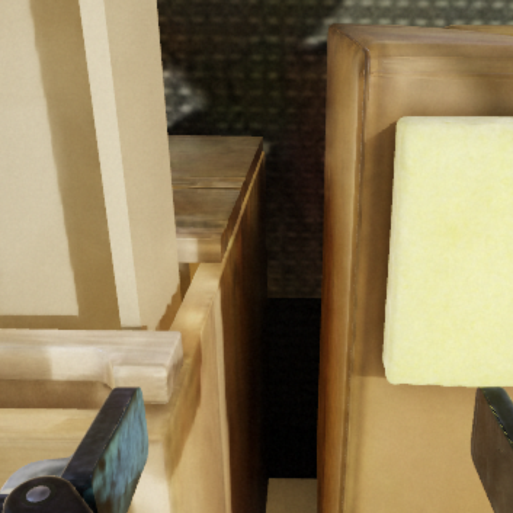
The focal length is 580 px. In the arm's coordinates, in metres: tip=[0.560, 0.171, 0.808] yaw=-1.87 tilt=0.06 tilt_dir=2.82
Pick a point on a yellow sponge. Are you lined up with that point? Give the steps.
Yellow sponge: at (489, 307)
Going straight down, the gripper lands at: (310, 95)
Offset right in the image ≈ 0.075 m
Offset up in the image ≈ -0.011 m
Image right, in the arm's axes = (cos(yaw), sin(yaw)) = (cos(-1.87), sin(-1.87)) = (-0.295, -0.956)
Image up, in the arm's axes = (-sin(yaw), cos(yaw)) = (0.956, -0.295)
Move = offset right * image right + offset up * image up = 0.075 * (-0.295, -0.956) + (-0.011) * (0.956, -0.295) = (-0.033, -0.068) m
New position = tip + move = (0.560, 0.171) + (-0.033, -0.068) = (0.527, 0.103) m
Distance to move = sqrt((-0.033)^2 + (-0.068)^2) = 0.076 m
Lined up (within 0.02 m)? 0.076 >= 0.02, so no
